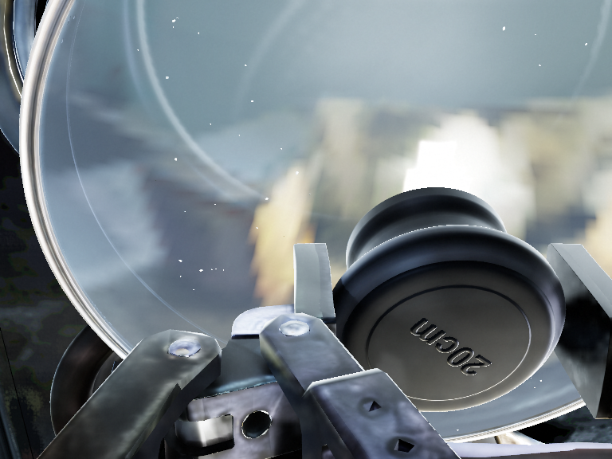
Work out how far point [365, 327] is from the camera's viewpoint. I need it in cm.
Depth: 14.9 centimeters.

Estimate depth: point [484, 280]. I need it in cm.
That's 14.2 centimeters.

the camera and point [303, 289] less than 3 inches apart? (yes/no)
No.

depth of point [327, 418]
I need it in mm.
Point [327, 418] sits about 95 millimeters away.

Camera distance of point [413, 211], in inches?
About 6.4 inches.

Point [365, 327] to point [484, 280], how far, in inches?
I get 1.0 inches.

